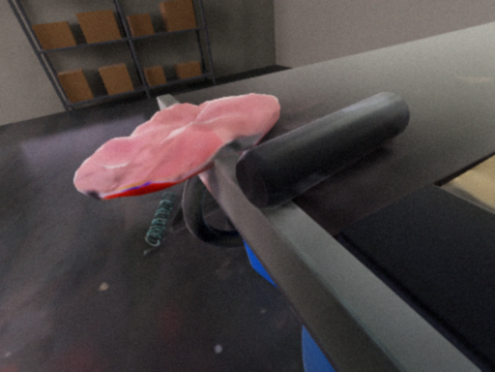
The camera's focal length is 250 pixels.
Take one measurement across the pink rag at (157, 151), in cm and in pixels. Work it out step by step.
Actual size ~ 19.6 cm
Endpoints: (77, 189), (275, 97)
Size in the image = sqrt((275 - 77)**2 + (189 - 97)**2) = 218 px
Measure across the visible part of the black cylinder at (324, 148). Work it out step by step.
Actual size ~ 3.4 cm
Endpoints: (313, 122), (335, 173)
Size in the image = sqrt((335 - 313)**2 + (173 - 122)**2) = 56 px
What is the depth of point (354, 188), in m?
0.157
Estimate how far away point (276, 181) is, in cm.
12.5
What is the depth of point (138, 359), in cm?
83.3
